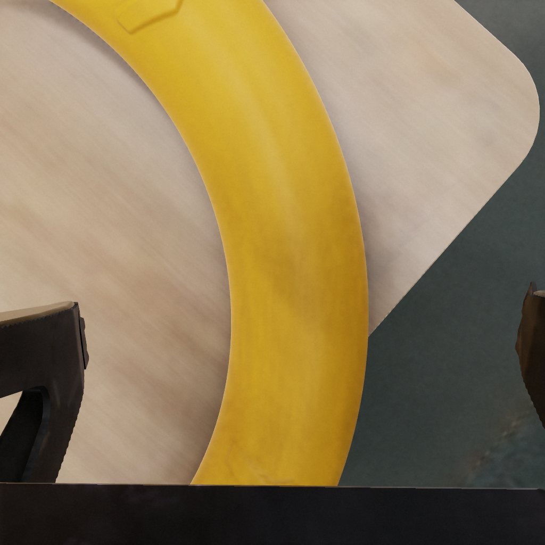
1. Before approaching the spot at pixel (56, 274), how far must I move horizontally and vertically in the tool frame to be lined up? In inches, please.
left: 3.0 / down: 1.0
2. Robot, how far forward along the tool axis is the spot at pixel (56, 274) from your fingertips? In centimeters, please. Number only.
8.1
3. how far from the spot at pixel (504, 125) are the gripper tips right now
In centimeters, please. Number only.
11.9
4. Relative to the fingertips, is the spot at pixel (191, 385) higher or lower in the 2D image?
lower
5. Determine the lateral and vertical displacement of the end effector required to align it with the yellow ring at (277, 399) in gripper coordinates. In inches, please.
left: 0.2 / down: 1.5
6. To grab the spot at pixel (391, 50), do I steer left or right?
right
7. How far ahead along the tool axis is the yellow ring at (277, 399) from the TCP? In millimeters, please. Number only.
32
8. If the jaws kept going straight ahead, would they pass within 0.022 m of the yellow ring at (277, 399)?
no
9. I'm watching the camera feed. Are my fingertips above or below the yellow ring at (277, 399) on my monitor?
above
